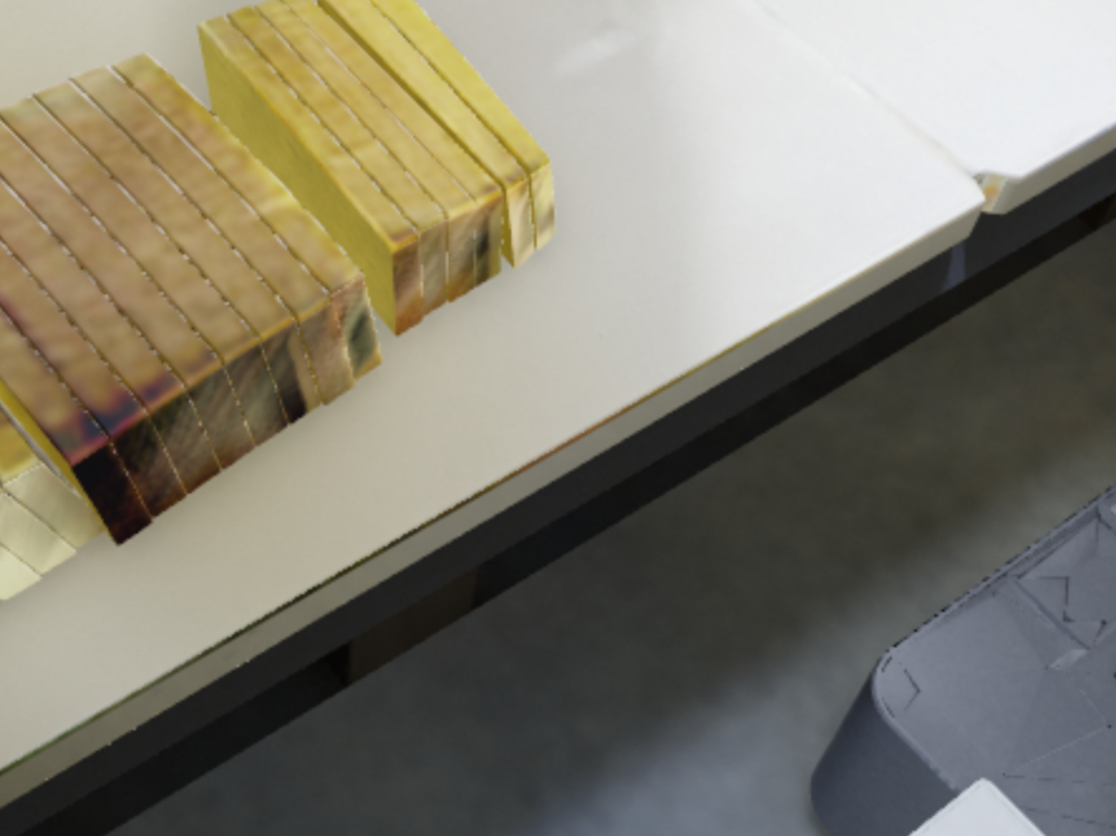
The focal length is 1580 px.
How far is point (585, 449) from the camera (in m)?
0.45
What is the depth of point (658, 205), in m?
0.50
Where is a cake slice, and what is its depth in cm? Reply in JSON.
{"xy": [66, 107], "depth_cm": 43.2}
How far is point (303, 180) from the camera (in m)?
0.46
